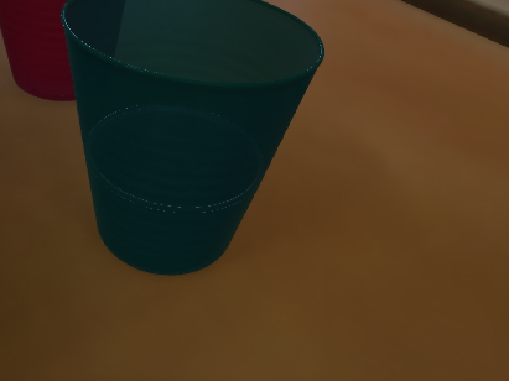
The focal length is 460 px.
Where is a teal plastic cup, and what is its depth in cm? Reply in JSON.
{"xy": [177, 108], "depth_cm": 10.9}
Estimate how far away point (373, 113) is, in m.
0.28
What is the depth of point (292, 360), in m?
0.14
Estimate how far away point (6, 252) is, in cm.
16.2
